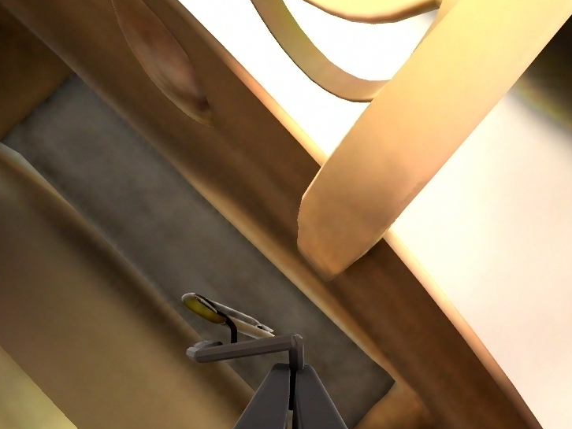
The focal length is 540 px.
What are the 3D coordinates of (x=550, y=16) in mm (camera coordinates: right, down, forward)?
(35, -26, 71)

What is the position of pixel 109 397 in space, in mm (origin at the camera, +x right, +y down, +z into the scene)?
(-48, 50, 145)

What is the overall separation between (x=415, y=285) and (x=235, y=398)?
0.605 ft

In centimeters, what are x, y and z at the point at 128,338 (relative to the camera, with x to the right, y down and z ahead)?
(-5.8, 4.5, 19.5)

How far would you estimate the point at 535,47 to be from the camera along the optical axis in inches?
2.82

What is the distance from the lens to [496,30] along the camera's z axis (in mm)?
75

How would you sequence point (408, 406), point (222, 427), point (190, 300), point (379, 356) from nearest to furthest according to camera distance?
point (222, 427) < point (190, 300) < point (379, 356) < point (408, 406)

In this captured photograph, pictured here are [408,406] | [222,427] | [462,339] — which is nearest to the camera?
[462,339]

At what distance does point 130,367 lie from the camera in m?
0.174

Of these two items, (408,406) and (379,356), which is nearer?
(379,356)

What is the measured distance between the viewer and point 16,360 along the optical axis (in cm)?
12.2

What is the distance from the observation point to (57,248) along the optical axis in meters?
0.220

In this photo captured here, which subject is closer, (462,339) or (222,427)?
(462,339)

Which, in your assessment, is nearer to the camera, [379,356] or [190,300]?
[190,300]

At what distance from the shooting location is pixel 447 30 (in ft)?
0.257

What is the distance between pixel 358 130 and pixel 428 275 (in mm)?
33

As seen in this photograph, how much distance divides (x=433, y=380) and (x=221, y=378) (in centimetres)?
15.1

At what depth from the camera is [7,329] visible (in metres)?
0.131

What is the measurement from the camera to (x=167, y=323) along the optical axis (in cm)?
28.2

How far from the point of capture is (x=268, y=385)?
95 mm

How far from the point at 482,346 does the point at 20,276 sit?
135 millimetres

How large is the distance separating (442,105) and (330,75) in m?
0.232

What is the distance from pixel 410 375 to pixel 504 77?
0.180 meters
